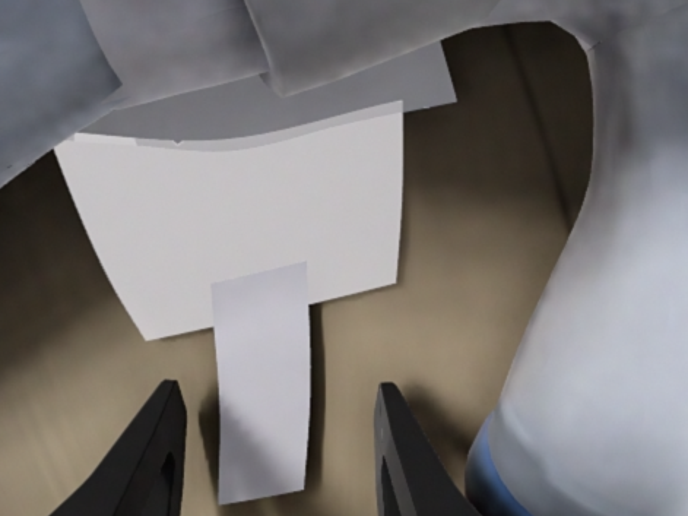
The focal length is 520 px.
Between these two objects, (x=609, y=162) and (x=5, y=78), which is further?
(x=609, y=162)

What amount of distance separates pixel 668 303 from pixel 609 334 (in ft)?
0.039

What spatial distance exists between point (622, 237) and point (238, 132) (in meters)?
0.081

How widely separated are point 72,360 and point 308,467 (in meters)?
0.064

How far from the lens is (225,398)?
113 mm

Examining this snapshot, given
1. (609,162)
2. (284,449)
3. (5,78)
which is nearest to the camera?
(5,78)

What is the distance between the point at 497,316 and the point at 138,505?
9.0cm

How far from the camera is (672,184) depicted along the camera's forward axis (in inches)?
2.55

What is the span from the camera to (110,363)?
11.6 centimetres

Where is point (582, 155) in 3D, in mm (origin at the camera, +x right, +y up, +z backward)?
(62, 26, -124)

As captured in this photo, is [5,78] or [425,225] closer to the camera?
[5,78]

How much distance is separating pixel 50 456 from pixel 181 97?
99 millimetres

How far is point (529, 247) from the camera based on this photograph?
4.88 inches

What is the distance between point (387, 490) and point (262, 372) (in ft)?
0.124

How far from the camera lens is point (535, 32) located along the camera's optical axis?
120 millimetres

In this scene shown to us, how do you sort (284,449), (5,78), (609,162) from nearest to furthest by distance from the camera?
(5,78) < (609,162) < (284,449)

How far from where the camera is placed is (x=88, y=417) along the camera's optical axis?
117mm

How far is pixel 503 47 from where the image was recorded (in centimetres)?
12.0

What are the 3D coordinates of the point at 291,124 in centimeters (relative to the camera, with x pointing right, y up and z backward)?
(-1.2, 2.9, -11.3)

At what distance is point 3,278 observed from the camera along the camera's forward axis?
0.112m

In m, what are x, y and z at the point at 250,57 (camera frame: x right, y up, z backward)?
(-0.013, 0.028, -0.070)

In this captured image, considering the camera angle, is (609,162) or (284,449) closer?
(609,162)

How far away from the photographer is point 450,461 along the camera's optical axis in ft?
0.414
